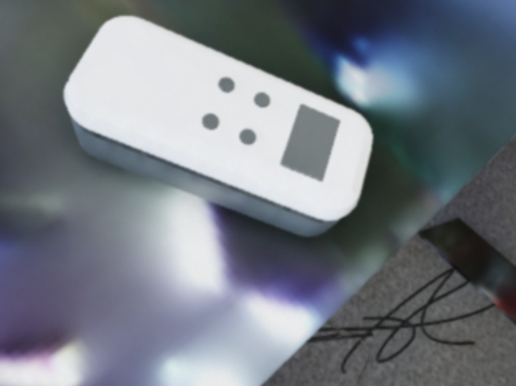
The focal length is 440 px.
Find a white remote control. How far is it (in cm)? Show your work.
Location: (270, 164)
Edges: (74, 68), (360, 192)
Apparent size = √((360 − 74)² + (192 − 68)²) = 312 px
Physical size ≈ 7.7 cm
Distance = focal length × physical size / apparent size = 440 × 7.7 / 312 = 10.9 cm
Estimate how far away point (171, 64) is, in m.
0.114
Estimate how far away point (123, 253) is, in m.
0.121
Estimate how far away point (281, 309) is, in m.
0.128
